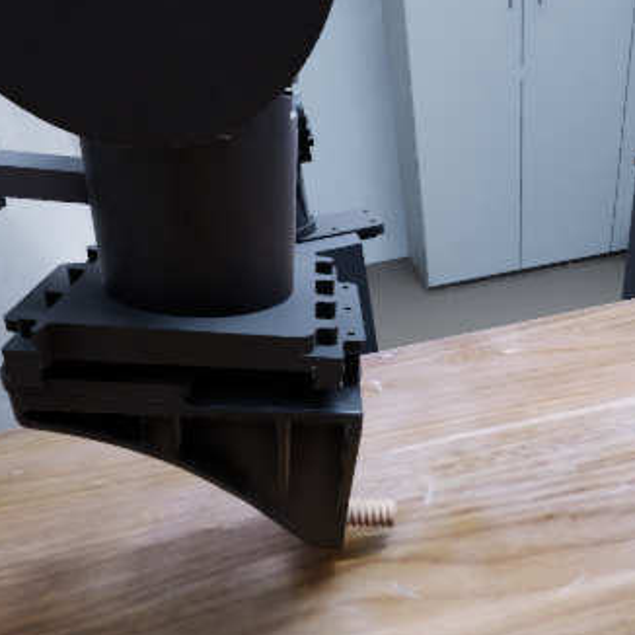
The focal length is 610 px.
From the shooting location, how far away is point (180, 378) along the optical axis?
0.584ft

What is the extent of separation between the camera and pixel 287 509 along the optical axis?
0.707ft

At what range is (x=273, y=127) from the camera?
17.0 cm

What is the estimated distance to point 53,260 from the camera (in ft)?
4.369

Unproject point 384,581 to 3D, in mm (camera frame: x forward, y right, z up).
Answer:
(220, 27, -107)

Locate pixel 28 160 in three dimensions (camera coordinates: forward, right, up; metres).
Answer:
(0.189, -0.076, 0.037)

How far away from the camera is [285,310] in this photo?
0.185 m

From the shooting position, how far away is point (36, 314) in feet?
0.562

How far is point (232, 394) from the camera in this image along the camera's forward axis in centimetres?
18.4

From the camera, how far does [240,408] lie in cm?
17.8

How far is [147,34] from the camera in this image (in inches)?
3.66
